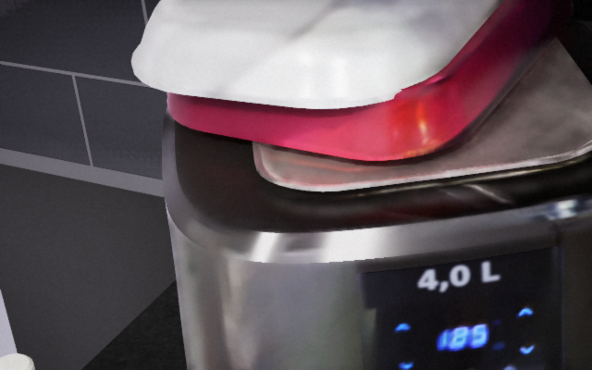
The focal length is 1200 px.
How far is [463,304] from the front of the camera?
606 millimetres

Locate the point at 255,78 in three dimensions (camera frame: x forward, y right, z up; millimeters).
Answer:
(627, -21, 56)

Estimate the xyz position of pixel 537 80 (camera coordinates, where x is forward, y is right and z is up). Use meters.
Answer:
(0.713, 0.144, 0.062)

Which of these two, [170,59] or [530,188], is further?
[170,59]

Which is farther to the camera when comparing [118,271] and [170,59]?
[118,271]

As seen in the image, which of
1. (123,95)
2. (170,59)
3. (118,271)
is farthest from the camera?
(118,271)

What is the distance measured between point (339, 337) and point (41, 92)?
66.3 cm

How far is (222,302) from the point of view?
2.046 feet

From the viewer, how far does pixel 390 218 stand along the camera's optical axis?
597mm

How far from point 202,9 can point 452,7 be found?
0.453 ft

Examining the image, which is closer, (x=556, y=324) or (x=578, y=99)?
(x=556, y=324)

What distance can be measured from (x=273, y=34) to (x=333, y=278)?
13.2 centimetres

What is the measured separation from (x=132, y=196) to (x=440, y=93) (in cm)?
63.2

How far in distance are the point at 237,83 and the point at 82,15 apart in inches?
20.47

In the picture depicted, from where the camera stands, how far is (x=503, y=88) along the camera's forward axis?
67.9 centimetres

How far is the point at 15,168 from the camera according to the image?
127.1cm

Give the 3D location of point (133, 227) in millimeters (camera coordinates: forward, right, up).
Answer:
(1224, -166, -43)

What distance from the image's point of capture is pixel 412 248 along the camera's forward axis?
0.59m

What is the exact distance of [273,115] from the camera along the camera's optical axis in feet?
2.12

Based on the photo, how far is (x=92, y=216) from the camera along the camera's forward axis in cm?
124.7

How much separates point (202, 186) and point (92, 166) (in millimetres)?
583

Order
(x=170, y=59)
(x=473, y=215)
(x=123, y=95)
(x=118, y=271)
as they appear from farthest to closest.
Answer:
(x=118, y=271)
(x=123, y=95)
(x=170, y=59)
(x=473, y=215)

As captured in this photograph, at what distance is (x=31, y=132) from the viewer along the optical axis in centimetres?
122.7
